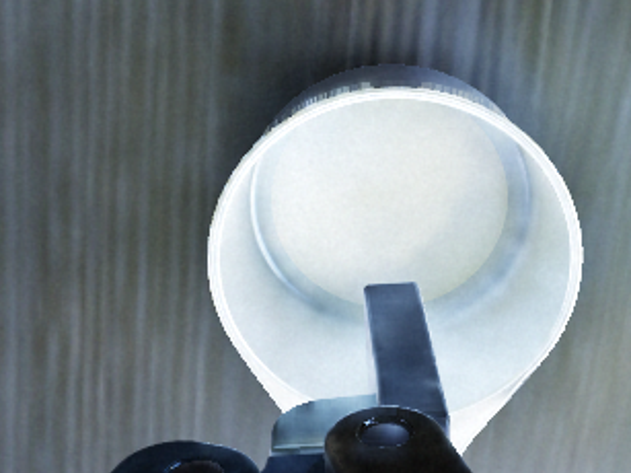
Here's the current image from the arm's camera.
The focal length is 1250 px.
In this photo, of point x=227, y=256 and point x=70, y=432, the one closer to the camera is point x=227, y=256.
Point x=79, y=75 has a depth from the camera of 239 mm.
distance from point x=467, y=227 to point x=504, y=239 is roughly 8 mm
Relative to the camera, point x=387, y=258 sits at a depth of 250 mm.
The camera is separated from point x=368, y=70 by 227 mm.
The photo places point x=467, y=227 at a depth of 247 mm.
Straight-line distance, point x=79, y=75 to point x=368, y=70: 57 mm.
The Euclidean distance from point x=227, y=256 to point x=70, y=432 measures 69 mm.
